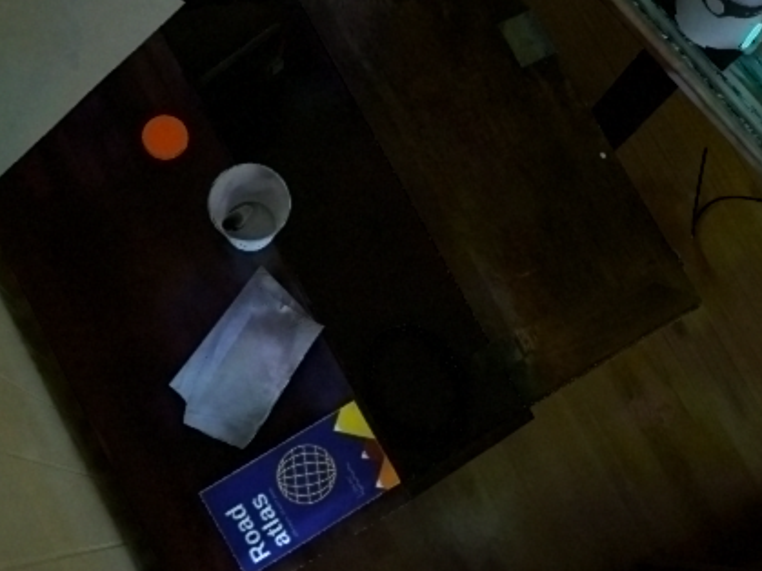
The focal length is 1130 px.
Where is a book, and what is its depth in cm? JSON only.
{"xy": [273, 484], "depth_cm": 124.1}
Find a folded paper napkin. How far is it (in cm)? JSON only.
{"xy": [266, 344], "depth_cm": 130.5}
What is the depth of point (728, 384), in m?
2.570
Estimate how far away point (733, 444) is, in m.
2.534
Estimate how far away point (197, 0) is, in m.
1.493
